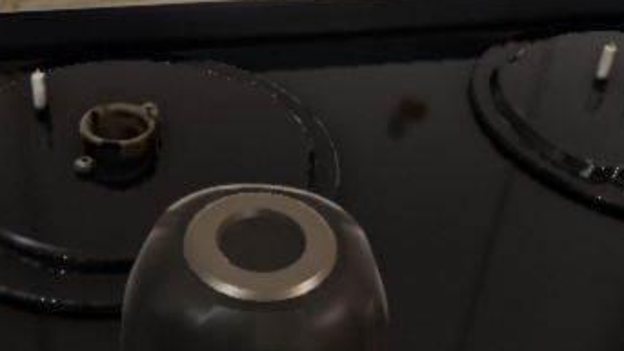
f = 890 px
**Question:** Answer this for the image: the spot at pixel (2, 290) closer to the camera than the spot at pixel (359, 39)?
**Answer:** yes

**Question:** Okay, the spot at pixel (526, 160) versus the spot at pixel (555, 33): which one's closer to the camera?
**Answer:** the spot at pixel (526, 160)

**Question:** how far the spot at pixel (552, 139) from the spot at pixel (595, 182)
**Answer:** 2.6 centimeters

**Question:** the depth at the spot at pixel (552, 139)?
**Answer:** 36.2 centimeters

